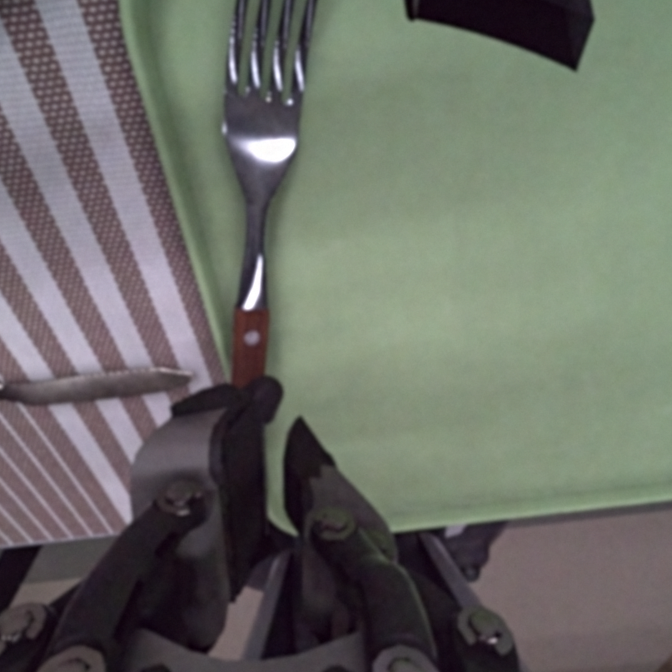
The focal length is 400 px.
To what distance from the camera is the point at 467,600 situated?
0.37 m

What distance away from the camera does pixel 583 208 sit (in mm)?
157

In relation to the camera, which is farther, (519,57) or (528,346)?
(528,346)

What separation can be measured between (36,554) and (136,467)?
1360 millimetres

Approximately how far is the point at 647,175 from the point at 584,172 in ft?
0.07

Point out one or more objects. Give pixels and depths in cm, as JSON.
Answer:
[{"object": "fork", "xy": [261, 157], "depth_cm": 13.0}]

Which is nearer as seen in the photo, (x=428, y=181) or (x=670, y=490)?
(x=428, y=181)

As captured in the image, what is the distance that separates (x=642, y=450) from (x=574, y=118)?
0.18 m

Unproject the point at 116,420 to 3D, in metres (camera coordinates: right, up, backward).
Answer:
(-0.108, -0.042, -0.186)

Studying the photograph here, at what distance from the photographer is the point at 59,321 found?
0.16 metres

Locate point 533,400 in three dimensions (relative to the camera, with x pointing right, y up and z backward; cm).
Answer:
(9.4, -3.2, -20.1)

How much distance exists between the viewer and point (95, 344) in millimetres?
165

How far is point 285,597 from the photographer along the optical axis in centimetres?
45.6

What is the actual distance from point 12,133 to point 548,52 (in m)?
0.17

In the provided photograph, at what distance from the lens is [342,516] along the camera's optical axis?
0.08 m

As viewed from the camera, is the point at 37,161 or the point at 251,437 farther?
the point at 37,161

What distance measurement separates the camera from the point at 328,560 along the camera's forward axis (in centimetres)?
7.5

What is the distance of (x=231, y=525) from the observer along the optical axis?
0.10 metres
